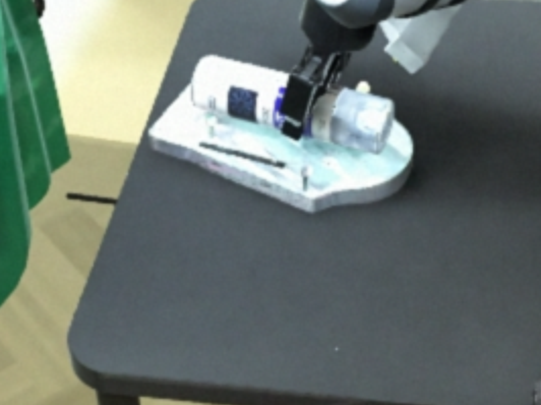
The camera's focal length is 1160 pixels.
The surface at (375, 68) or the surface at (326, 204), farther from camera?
the surface at (375, 68)

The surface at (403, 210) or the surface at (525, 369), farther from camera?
the surface at (403, 210)

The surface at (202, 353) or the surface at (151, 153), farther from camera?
the surface at (151, 153)

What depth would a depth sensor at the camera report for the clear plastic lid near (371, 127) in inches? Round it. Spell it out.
forty-six inches

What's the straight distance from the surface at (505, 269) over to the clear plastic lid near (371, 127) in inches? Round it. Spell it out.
eight inches

